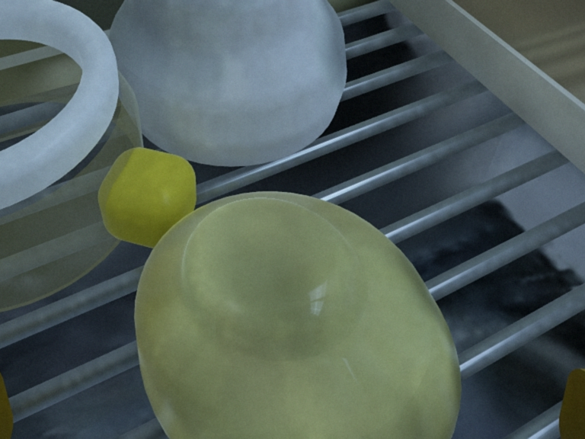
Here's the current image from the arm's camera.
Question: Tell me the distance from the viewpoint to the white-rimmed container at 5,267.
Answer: 11.4 cm

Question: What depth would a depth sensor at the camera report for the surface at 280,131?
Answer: 14.2 cm

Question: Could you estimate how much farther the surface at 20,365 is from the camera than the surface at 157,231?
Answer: 9.6 cm

